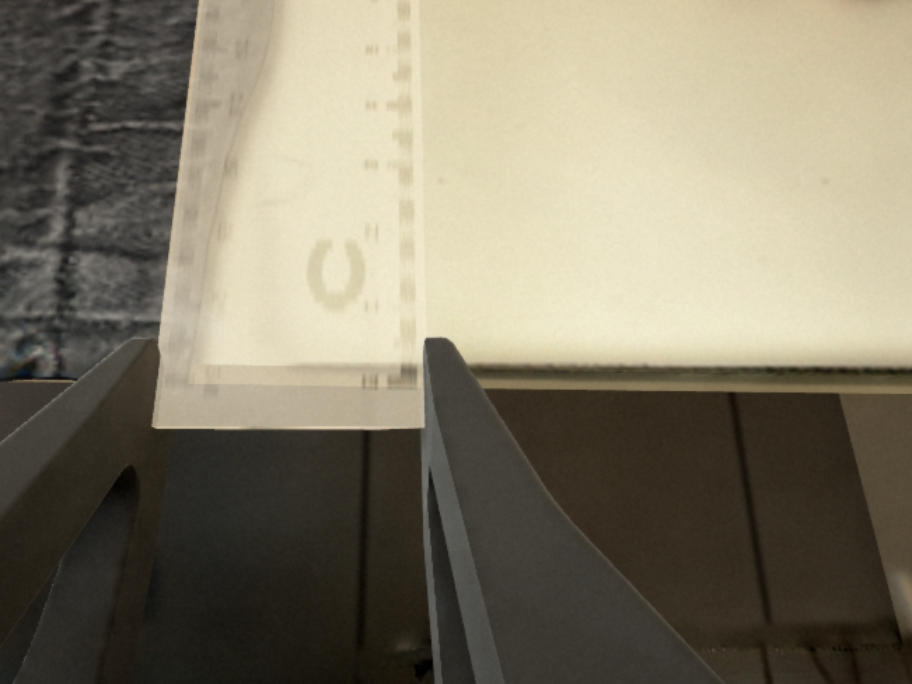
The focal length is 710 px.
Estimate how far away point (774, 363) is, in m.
0.140
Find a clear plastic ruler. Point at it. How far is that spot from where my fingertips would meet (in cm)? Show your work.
Where the fingertips would meet: pixel (294, 372), depth ≈ 9.0 cm
Clear plastic ruler: pixel (324, 125), depth ≈ 10.0 cm
Forward = object depth − fingertip depth = 10.0 − 9.0 = 1.0 cm
Right of the fingertips ≈ 0.3 cm
Down from the fingertips ≈ -3.3 cm
Straight-line distance = √(forward² + right² + down²) = √(1.0² + 0.3² + (-3.3)²) = 3.5 cm
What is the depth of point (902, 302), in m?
0.146
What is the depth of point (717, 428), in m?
0.884
